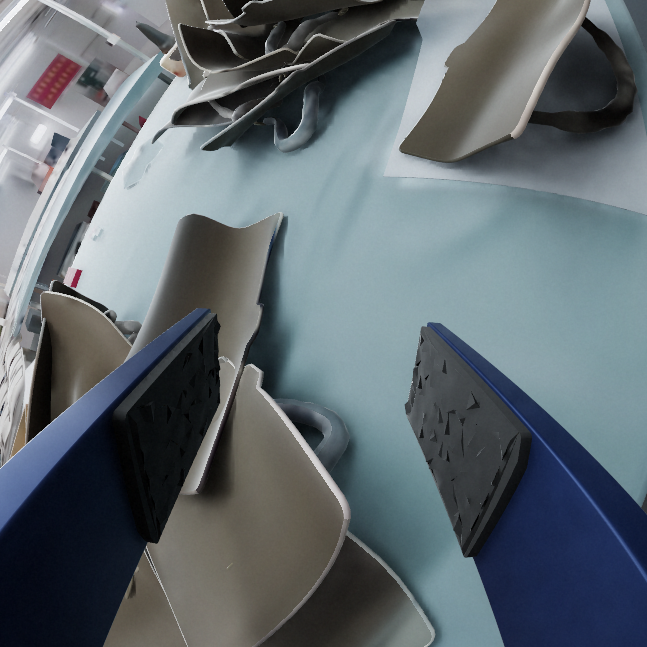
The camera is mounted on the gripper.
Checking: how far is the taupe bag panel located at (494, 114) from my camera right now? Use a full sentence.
The taupe bag panel located at (494, 114) sits 205 mm from the camera.
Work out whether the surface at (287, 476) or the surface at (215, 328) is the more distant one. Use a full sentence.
Of the surface at (287, 476) and the surface at (215, 328), the one with the larger depth is the surface at (287, 476).
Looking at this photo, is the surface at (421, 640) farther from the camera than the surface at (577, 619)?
Yes
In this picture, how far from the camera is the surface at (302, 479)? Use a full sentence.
The surface at (302, 479) is at a depth of 174 mm.
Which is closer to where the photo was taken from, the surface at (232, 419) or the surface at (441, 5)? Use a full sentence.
Between the surface at (232, 419) and the surface at (441, 5), the one more in the foreground is the surface at (232, 419).
